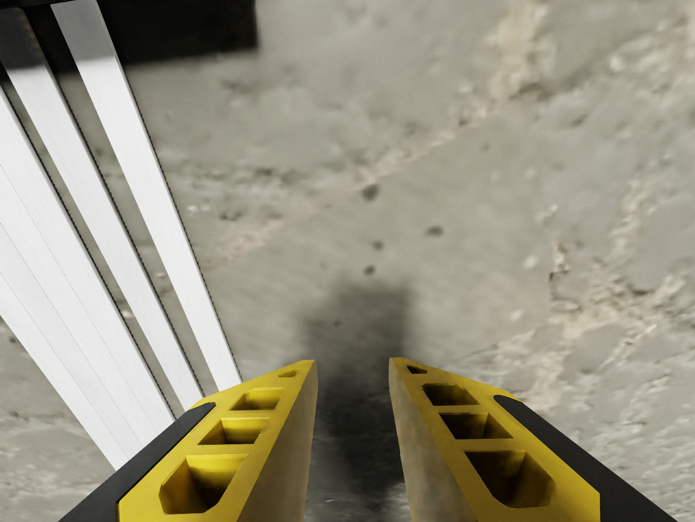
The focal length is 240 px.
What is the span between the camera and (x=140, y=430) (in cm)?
15.0

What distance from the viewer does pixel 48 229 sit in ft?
0.338

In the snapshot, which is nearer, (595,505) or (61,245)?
(595,505)

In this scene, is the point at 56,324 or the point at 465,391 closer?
the point at 465,391

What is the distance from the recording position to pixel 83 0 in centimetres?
7.6

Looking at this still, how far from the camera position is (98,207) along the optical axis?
100 mm

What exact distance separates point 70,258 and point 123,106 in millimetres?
73

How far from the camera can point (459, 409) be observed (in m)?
0.055

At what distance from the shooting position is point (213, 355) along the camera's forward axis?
0.129 meters

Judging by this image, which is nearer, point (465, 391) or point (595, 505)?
point (595, 505)

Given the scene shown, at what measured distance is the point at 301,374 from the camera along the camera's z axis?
0.074 meters

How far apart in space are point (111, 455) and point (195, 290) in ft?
0.488

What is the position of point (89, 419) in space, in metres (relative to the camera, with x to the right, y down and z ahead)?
(-0.157, 0.096, 0.146)

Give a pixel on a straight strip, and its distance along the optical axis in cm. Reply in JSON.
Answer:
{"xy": [117, 100], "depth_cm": 8.6}

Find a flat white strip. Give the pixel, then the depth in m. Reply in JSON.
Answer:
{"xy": [95, 295], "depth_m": 0.115}

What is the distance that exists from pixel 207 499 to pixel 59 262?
127 millimetres

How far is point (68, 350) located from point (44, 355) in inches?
0.56

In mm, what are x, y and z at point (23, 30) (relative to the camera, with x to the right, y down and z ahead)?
(-106, -75, 79)

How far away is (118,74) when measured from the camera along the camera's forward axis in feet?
0.273
